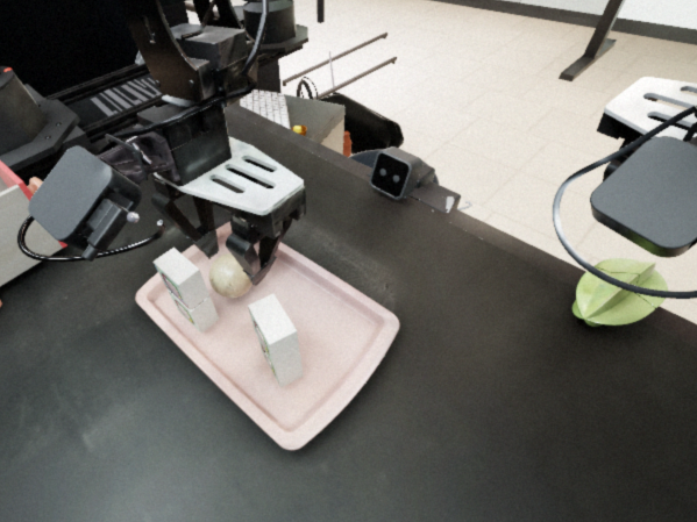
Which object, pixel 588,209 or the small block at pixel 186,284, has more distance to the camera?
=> pixel 588,209
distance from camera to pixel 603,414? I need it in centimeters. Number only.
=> 31.9
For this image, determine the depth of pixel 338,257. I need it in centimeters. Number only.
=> 40.4
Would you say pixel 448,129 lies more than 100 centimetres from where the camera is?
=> yes
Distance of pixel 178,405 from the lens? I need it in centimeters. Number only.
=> 28.9
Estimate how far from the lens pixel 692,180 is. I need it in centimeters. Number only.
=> 21.7
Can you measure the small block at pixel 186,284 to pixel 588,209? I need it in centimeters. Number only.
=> 172.3
